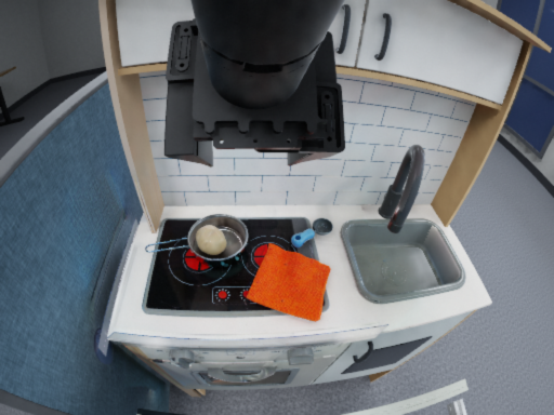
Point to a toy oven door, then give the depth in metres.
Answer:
[222,376], 0.418 metres

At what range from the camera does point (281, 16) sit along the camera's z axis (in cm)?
6.4

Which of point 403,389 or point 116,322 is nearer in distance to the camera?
point 116,322

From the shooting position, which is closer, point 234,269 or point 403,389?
point 234,269

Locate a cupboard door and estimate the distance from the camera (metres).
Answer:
(408, 42), 0.280 metres

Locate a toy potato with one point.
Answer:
(206, 242)

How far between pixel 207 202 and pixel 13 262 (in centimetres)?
36.3

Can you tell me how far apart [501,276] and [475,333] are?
0.495m

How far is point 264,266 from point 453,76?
414mm

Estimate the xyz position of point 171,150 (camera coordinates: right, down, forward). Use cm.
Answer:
(-6.9, -3.7, 16.8)

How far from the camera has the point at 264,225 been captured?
1.620 ft

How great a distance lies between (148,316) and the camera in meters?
0.346

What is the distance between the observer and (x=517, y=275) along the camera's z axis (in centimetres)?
119.2

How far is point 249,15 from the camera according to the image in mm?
64

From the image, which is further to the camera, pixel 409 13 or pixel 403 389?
pixel 403 389

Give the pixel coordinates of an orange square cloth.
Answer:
(303,295)

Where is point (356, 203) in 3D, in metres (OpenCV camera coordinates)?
(0.167, -0.008, 0.560)

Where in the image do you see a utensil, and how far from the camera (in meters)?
(319, 223), 0.501 meters

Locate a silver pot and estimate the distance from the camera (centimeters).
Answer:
[237,238], 46.2 centimeters

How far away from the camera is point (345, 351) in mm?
433

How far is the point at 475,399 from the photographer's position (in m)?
0.716

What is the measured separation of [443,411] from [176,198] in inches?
46.18

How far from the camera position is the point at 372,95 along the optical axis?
39.6 cm
